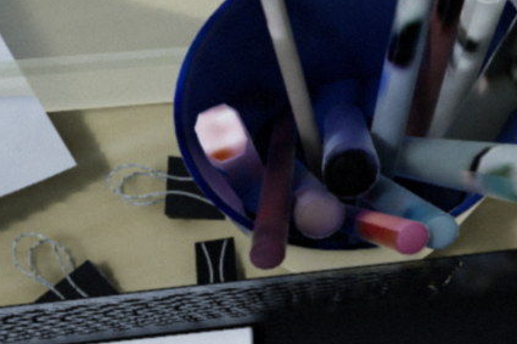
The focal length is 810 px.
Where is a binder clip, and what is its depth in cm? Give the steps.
Pixel: (181, 182)
Edges: (165, 213), (168, 155)
Apparent size = sqrt((168 - 165)^2 + (213 - 155)^2) = 58 px
Real size ≈ 2.3 cm
Distance from the camera = focal length * real size / apparent size = 810 * 2.3 / 58 = 32.1 cm
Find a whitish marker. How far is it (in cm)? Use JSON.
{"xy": [495, 167], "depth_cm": 21.1}
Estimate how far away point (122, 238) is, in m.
0.322
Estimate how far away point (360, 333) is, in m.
0.183
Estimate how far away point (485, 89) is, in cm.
24.4
